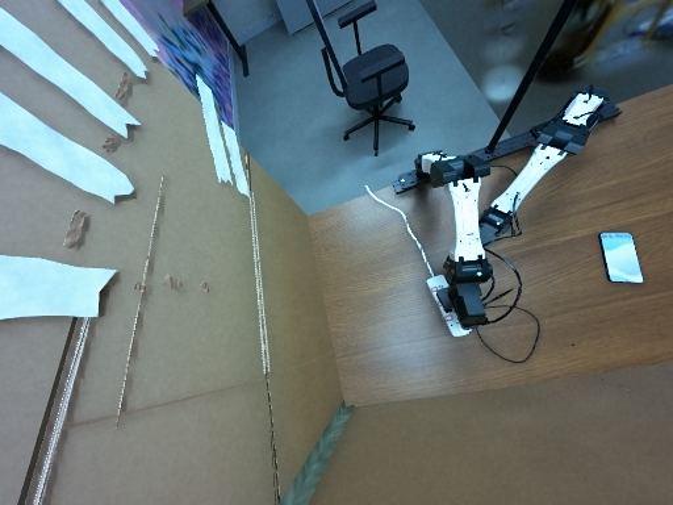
> Could you estimate how far the phone at (615, 243) is from the camera (mm)?
652 mm
> how far away is the phone at (615, 243) from the point at (400, 313)
(in mm)
700 mm
> Which one's nearer, the point at (400, 313) or the point at (285, 182)?
The point at (400, 313)
> Is the camera closer to the point at (293, 228) than to the point at (205, 279)? Yes or no?
No
> What's the camera's distance to the point at (606, 275) (mm)?
643 mm
> How far off is the point at (638, 407) from whoever took this picture (mm)?
432 mm
> How far away from the viewer does the point at (663, 253) sit (mm)?
622 mm
> Let me check the distance from the point at (205, 279) to the point at (293, 228). (in mm)
474 mm
